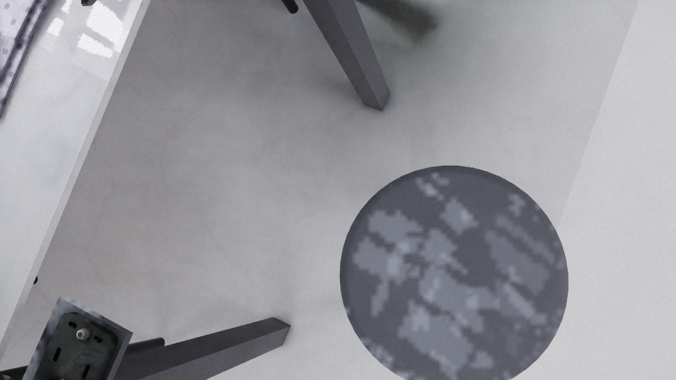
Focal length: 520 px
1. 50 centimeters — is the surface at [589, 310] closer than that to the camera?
no
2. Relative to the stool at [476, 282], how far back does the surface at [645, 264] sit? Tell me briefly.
By about 36.9 centimeters.
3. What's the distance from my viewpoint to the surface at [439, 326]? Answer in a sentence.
It's about 75.6 centimeters away.
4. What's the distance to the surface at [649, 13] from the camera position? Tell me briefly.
About 119.3 centimeters.
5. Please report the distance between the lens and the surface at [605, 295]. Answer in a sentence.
I'd say 113.1 centimeters.
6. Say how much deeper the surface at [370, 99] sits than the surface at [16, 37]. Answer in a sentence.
I'd say 58.9 centimeters.
